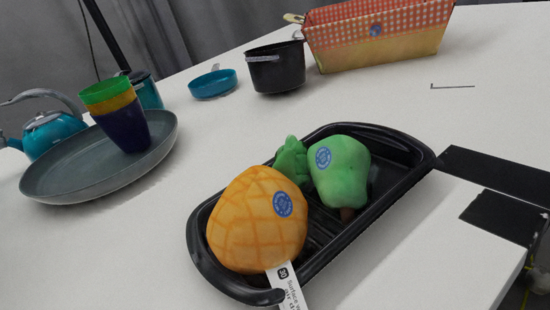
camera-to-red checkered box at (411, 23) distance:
0.535 metres
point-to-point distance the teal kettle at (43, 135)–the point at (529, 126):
0.734 metres
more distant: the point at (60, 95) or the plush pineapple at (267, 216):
The point at (60, 95)
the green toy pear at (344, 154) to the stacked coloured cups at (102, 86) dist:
0.433 metres
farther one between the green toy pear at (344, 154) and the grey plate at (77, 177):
The grey plate
